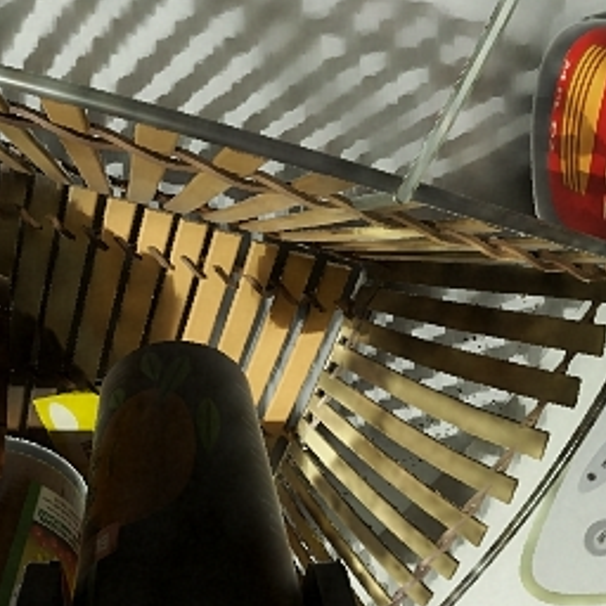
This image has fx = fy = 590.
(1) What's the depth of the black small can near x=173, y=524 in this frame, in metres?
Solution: 0.094 metres
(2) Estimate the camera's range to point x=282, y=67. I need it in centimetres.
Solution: 18.2 centimetres
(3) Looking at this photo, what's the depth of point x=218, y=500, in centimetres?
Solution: 10.2 centimetres
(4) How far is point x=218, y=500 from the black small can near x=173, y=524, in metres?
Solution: 0.010 metres
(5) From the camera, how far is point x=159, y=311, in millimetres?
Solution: 207 millimetres
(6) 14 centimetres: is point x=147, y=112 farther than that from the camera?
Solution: No
